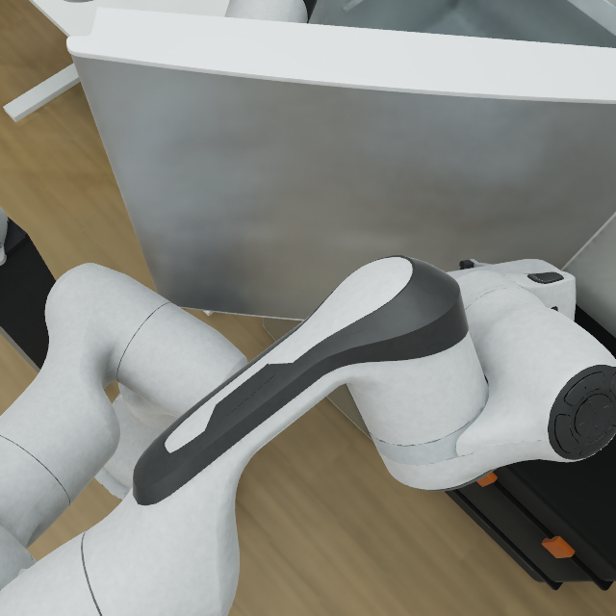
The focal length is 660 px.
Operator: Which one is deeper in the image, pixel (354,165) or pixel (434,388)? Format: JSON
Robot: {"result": "pixel (354,165)"}
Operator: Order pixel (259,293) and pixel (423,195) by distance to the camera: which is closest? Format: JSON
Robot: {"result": "pixel (423,195)"}
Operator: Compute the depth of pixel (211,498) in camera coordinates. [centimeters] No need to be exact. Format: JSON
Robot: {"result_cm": 43}
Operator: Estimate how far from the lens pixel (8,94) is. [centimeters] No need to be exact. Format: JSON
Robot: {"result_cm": 234}
